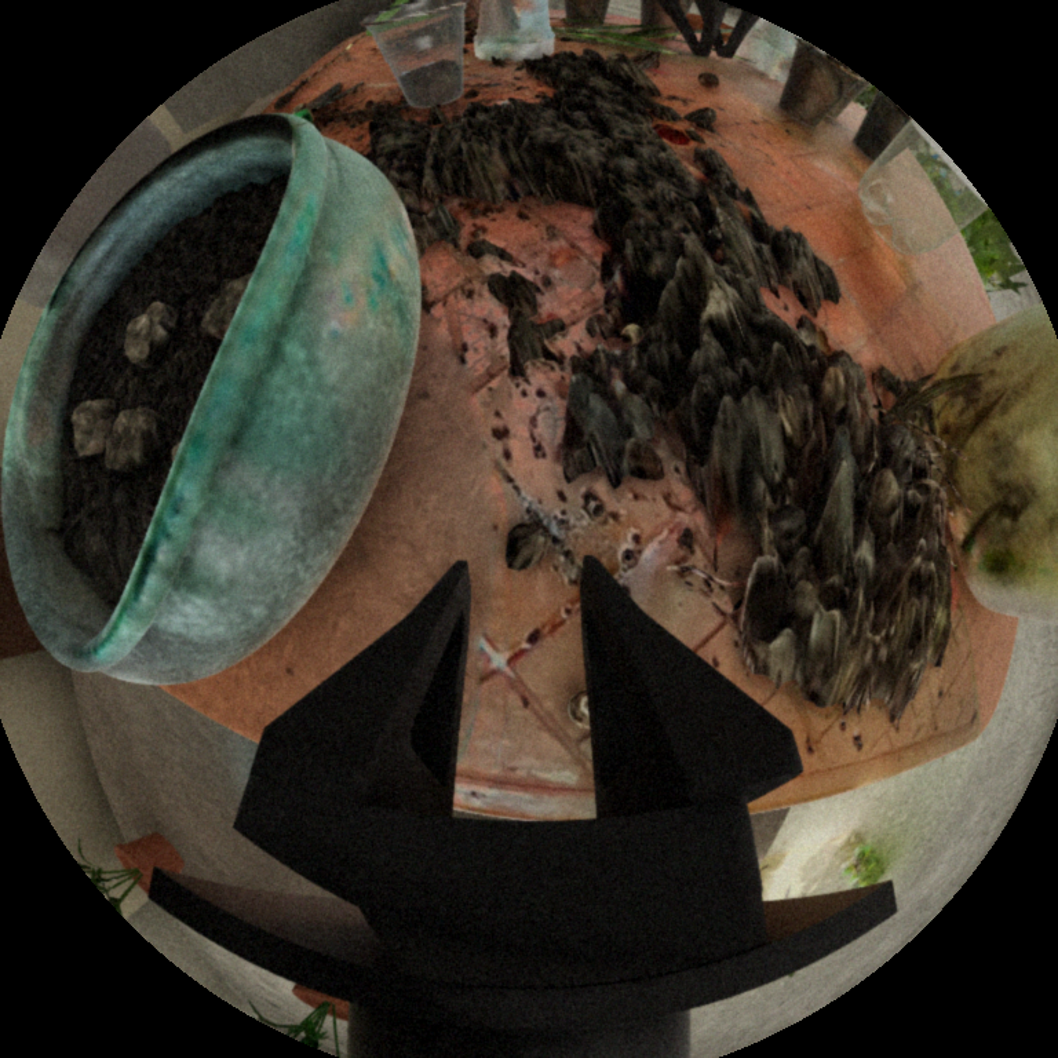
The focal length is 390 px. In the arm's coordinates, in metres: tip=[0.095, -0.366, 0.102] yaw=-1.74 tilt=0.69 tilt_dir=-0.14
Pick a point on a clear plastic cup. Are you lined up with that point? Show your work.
Clear plastic cup: at (426, 102)
Going straight down, the gripper lands at: (527, 565)
Error right in the image ≈ -0.077 m
Error up in the image ≈ 0.324 m
Image right, in the arm's axes = (cos(yaw), sin(yaw)) = (cos(-1.74), sin(-1.74)) = (-0.168, -0.986)
Image up, in the arm's axes = (-sin(yaw), cos(yaw)) = (0.986, -0.168)
Move = error right × image right + error up × image up = -0.077 × (-0.168, -0.986) + 0.324 × (0.986, -0.168) = (0.332, 0.021) m
Target = tip + move = (0.095, -0.366) + (0.332, 0.021) = (0.427, -0.345) m
Distance to move = √(0.332² + 0.021²) = 0.333 m
Lined up (within 0.02 m)? 0.333 ≥ 0.02, so no
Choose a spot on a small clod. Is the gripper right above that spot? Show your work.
Small clod: at (526, 535)
Going straight down, the gripper lands at: (527, 565)
Error right in the image ≈ 0.000 m
Error up in the image ≈ 0.012 m
Image right, in the arm's axes = (cos(yaw), sin(yaw)) = (cos(-1.74), sin(-1.74)) = (-0.168, -0.986)
Image up, in the arm's axes = (-sin(yaw), cos(yaw)) = (0.986, -0.168)
Move = error right × image right + error up × image up = 0.000 × (-0.168, -0.986) + 0.012 × (0.986, -0.168) = (0.012, -0.002) m
Target = tip + move = (0.095, -0.366) + (0.012, -0.002) = (0.107, -0.368) m
Distance to move = √(0.012² + (-0.002)²) = 0.012 m
Lined up (within 0.02 m)? 0.012 < 0.02, so yes
